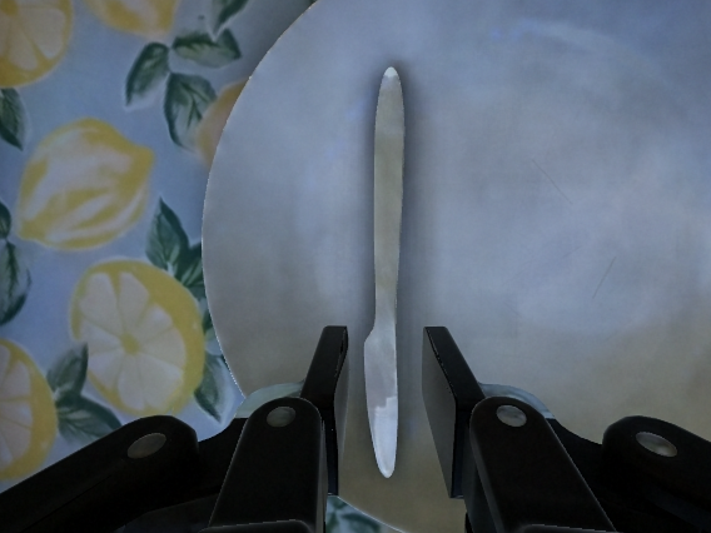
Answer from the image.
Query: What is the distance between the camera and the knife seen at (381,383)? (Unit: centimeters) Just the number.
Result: 12.9
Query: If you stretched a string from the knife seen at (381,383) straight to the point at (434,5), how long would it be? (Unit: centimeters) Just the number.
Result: 14.2
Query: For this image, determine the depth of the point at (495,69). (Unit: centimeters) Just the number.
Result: 12.6
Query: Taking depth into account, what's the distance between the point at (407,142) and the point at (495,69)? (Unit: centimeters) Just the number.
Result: 4.2
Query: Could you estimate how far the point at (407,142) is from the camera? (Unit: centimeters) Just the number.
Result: 13.6
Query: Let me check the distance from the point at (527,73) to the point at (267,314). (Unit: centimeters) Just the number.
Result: 13.9
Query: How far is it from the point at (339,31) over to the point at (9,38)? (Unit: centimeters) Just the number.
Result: 18.5
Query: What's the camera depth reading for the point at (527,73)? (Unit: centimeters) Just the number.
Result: 12.4
